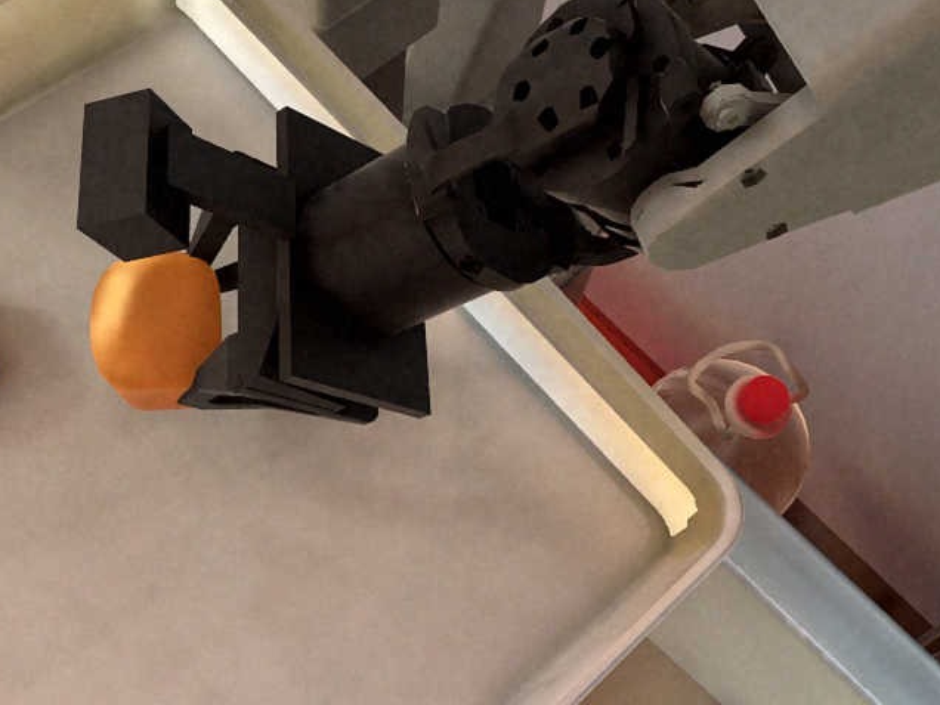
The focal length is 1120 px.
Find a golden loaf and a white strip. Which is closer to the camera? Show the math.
Golden loaf: pixel (141, 300), depth ≈ 41.8 cm
White strip: pixel (608, 427), depth ≈ 50.2 cm
Depths: 41.8 < 50.2
Closer to the camera: golden loaf
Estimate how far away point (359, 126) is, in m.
0.528
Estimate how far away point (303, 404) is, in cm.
39.7
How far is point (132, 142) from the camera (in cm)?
32.6
